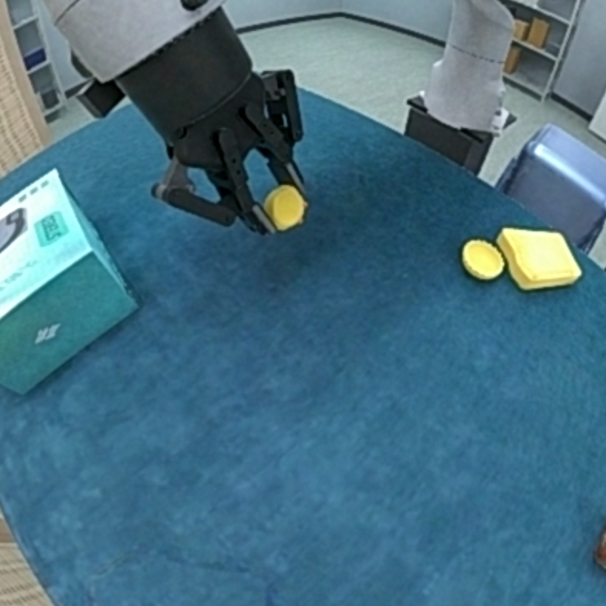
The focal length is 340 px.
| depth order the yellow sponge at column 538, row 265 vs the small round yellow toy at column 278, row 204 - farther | the yellow sponge |
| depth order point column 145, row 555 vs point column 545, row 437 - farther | point column 545, row 437 |
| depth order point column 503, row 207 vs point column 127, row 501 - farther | point column 503, row 207 |
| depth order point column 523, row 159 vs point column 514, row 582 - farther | point column 523, row 159 |
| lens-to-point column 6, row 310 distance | 0.198 metres |
